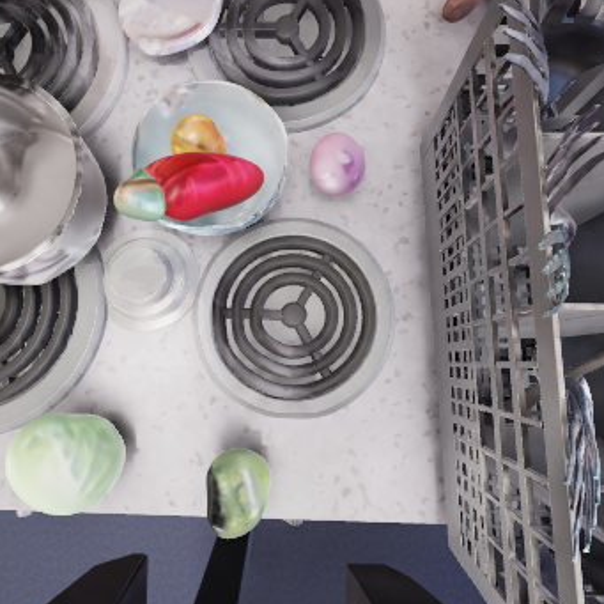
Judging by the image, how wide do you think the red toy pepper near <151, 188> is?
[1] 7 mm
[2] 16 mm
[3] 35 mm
3
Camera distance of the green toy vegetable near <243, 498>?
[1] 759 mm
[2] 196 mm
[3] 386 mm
2
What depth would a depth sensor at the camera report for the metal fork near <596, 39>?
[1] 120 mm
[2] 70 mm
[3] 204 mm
1
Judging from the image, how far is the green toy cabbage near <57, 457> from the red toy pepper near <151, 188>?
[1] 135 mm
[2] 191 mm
1
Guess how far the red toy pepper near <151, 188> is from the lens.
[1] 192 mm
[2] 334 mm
1
